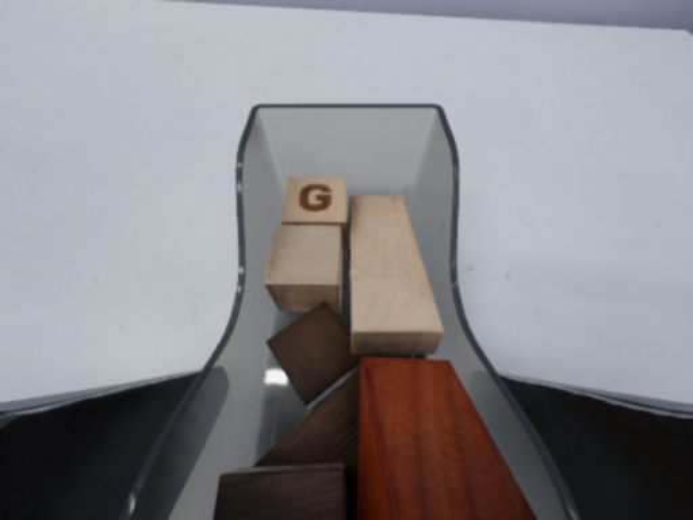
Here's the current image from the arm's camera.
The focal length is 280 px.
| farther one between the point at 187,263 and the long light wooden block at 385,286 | the point at 187,263 |
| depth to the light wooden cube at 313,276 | 4.4 inches |
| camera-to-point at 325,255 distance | 4.6 inches |
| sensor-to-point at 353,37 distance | 12.2 inches |
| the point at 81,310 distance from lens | 5.5 inches |
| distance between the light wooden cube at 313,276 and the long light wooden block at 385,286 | 1.1 inches |
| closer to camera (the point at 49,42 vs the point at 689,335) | the point at 689,335 |
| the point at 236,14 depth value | 13.6 inches |
